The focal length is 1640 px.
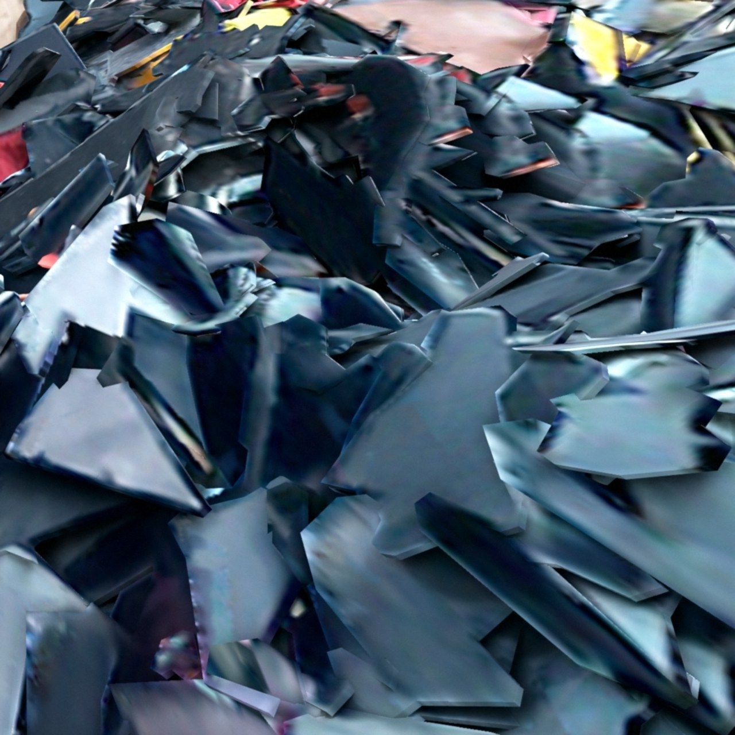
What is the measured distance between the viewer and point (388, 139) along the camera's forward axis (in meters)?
0.471

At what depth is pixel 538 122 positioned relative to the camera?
491 millimetres

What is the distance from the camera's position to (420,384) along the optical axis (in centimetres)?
36.6

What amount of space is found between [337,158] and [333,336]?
0.098 meters

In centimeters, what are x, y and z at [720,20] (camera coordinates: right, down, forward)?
(11.0, -10.8, 51.3)

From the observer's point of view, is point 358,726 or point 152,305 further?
point 152,305

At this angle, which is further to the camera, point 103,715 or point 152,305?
point 152,305

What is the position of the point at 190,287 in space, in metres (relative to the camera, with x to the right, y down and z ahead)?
(-0.044, -0.020, 0.412)

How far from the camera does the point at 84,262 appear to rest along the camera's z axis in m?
0.425

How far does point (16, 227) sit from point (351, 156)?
10.2 cm

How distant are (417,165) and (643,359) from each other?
0.465 feet

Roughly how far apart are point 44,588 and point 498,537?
0.120 m

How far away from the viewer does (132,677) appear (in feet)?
1.191

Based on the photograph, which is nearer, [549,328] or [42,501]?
[549,328]

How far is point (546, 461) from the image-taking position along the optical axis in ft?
1.075

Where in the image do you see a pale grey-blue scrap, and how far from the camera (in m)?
[236, 571], 0.362 m

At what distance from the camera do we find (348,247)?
0.458 m

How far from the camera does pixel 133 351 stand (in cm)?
41.0
